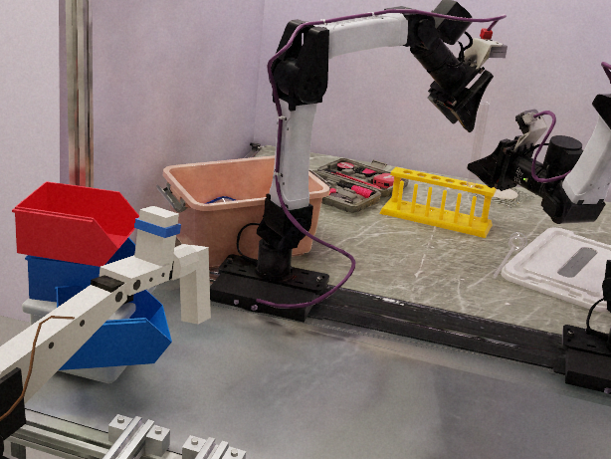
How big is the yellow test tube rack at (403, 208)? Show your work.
True size: about 21.6 cm
Edge pixels: (393, 190), (488, 212)
Apparent size = sqrt((488 - 393)^2 + (212 - 190)^2) = 98 px
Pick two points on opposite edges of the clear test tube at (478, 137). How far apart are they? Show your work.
True size: about 12.1 cm
Edge pixels: (475, 161), (485, 101)
Apparent size = sqrt((485 - 475)^2 + (161 - 101)^2) = 61 px
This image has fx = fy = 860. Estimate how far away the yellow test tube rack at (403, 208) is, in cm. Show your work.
Depth = focal length * true size / apparent size = 860 * 21.6 / 98 = 189.6 cm
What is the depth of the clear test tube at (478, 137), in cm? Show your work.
Depth = focal length * true size / apparent size = 860 * 12.1 / 61 = 170.6 cm
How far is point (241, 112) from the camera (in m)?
2.224
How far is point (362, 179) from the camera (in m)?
2.106
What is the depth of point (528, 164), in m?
1.626
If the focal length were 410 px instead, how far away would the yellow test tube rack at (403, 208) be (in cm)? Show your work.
Depth = focal length * true size / apparent size = 410 * 21.6 / 98 = 90.4 cm
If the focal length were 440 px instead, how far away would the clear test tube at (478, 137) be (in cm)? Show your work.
Depth = focal length * true size / apparent size = 440 * 12.1 / 61 = 87.3 cm
